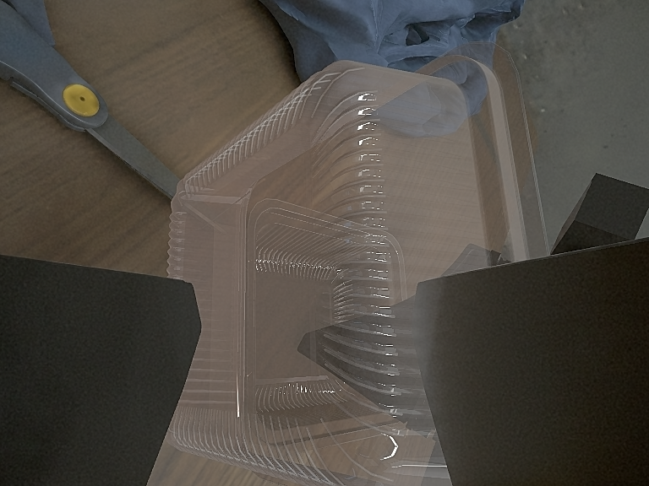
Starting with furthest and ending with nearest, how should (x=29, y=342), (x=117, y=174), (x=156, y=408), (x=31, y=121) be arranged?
(x=117, y=174), (x=31, y=121), (x=156, y=408), (x=29, y=342)

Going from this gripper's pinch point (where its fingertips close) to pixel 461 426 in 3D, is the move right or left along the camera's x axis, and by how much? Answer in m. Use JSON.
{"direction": "right", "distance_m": 0.021}

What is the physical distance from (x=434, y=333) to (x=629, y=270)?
0.043 metres

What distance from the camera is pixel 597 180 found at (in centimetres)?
20.8

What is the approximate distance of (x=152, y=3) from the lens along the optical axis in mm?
260

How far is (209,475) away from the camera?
0.226 m

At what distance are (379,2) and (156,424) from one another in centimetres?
30.5

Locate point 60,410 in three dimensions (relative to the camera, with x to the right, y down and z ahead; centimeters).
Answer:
(-2.5, 1.6, 4.2)

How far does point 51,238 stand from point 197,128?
105mm

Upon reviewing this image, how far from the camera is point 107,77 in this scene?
0.231 metres

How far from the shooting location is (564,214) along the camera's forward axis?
0.830 meters

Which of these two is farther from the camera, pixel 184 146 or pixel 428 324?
pixel 184 146

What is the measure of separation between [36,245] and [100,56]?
10.5 centimetres

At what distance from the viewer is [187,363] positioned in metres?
0.077

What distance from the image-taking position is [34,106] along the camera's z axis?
0.203 m

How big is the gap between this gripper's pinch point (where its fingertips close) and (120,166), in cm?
18.1

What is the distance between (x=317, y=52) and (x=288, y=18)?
31 millimetres

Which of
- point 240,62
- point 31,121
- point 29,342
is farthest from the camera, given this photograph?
point 240,62

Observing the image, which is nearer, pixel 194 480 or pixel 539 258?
pixel 539 258

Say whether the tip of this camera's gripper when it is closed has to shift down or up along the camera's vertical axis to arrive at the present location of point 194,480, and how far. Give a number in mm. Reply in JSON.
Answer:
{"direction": "down", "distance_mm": 105}

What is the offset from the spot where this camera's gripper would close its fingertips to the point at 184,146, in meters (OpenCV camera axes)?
(-0.076, -0.066, 0.172)

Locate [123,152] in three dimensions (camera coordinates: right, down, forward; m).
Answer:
(-0.098, -0.045, 0.220)

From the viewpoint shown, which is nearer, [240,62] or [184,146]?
[184,146]

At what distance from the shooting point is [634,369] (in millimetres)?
27

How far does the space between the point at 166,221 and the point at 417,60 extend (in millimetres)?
280

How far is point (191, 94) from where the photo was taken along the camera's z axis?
267 mm

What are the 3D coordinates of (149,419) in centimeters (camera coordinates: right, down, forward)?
(-2.4, 2.5, 6.2)
